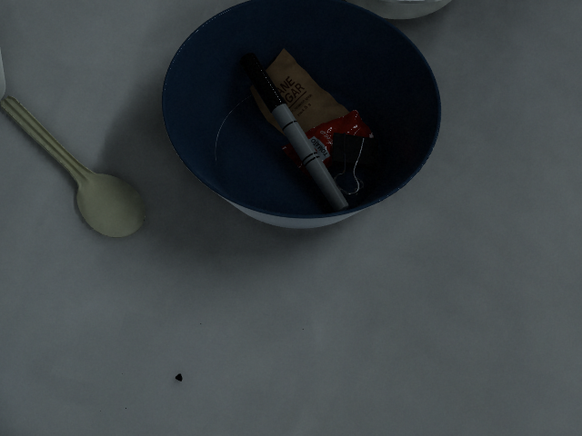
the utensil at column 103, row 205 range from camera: 0.549 m
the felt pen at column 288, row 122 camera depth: 0.564 m
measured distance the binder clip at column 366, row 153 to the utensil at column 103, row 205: 0.180 m
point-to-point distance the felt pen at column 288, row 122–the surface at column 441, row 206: 0.118 m
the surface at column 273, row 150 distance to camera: 0.584 m
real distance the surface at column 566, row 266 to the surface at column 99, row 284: 0.302 m
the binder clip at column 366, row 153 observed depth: 0.577 m
